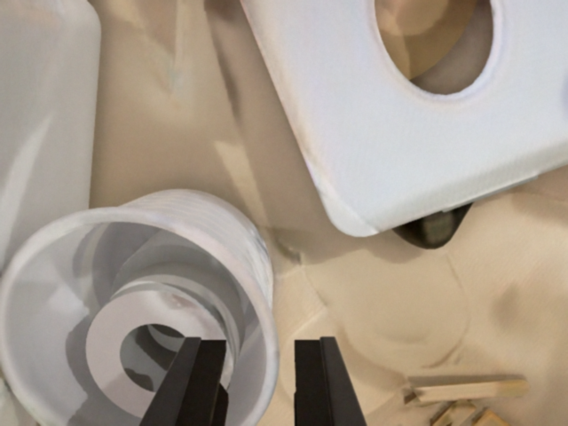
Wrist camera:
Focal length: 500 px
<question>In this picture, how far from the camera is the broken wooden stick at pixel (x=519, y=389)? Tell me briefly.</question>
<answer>227 mm, roughly.</answer>
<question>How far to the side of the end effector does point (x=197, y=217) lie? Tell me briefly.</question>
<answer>From here, 23 mm to the left.</answer>
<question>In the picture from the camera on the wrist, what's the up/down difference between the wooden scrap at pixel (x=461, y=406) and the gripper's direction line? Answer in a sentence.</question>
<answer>Go 64 mm down.</answer>
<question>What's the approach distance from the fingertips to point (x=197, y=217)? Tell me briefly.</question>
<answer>Around 37 mm to go.</answer>
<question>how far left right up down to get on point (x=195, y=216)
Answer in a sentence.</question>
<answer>Translate 24 mm to the left and 38 mm up.</answer>
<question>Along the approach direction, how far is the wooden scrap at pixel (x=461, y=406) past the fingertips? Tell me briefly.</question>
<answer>Looks like 70 mm.</answer>
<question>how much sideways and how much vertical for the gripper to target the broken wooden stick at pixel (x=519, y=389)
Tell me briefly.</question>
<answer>114 mm to the right and 53 mm down, roughly.</answer>
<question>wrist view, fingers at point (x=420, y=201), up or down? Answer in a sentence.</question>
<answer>The gripper should go up.</answer>
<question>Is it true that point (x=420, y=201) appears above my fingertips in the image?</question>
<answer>Yes.</answer>
